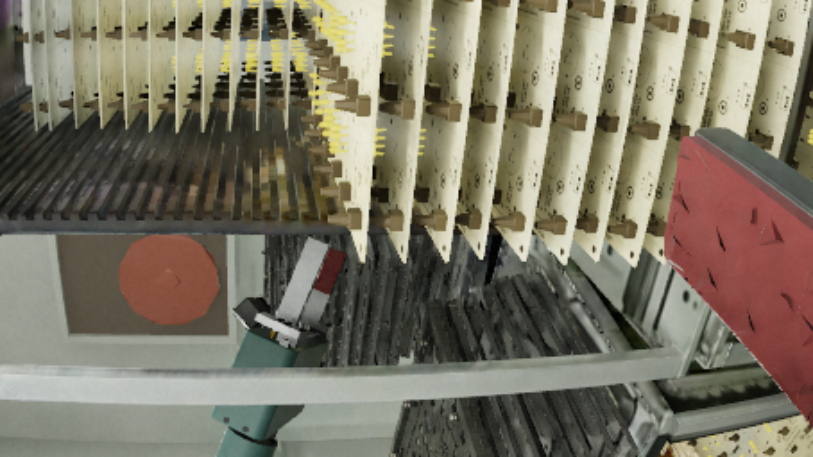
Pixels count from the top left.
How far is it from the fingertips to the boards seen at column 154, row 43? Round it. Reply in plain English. It's 42 cm.
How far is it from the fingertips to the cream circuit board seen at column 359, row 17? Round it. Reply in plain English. It's 25 cm.
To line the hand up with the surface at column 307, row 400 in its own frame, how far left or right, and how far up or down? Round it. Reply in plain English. Move 1 cm left and 23 cm down.
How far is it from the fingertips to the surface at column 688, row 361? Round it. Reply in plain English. It's 43 cm.
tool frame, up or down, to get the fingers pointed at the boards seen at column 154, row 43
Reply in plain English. The gripper should go down.
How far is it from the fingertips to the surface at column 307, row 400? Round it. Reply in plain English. It's 32 cm.
